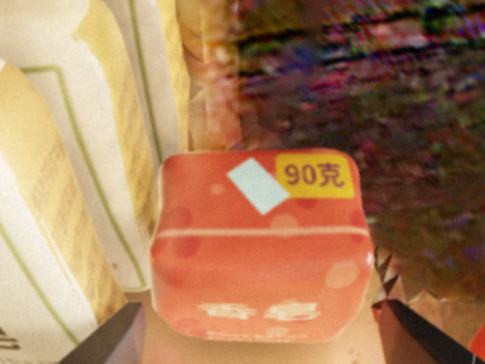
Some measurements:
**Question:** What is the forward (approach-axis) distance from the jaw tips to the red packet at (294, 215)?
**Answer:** approximately 1.4 cm

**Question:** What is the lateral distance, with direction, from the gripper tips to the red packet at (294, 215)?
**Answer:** right: 0.9 cm

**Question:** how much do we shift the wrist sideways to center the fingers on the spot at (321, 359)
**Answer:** right: 2.4 cm

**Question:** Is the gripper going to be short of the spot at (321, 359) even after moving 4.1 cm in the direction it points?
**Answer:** no

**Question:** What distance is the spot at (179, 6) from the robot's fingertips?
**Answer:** approximately 10.4 cm

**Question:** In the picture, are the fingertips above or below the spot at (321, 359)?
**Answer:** above

